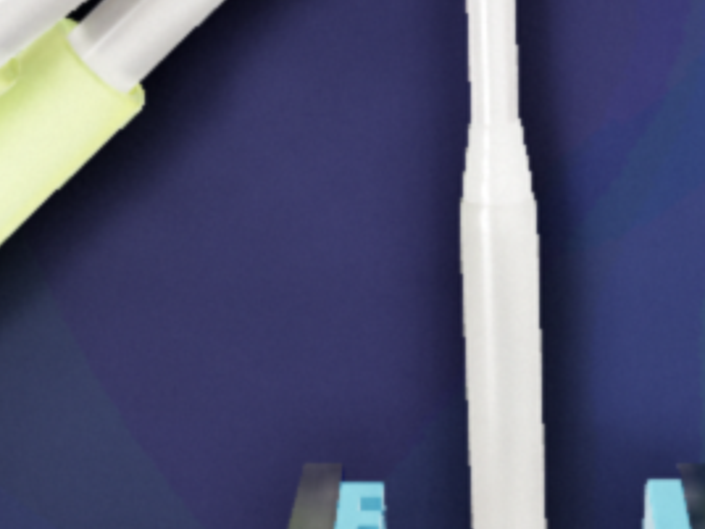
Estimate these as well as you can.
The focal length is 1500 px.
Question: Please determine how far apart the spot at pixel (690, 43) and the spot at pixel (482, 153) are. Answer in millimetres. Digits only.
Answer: 25

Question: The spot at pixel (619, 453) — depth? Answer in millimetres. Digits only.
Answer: 165

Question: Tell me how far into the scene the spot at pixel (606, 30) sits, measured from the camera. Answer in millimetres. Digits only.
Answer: 152

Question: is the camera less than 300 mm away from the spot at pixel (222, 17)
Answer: yes

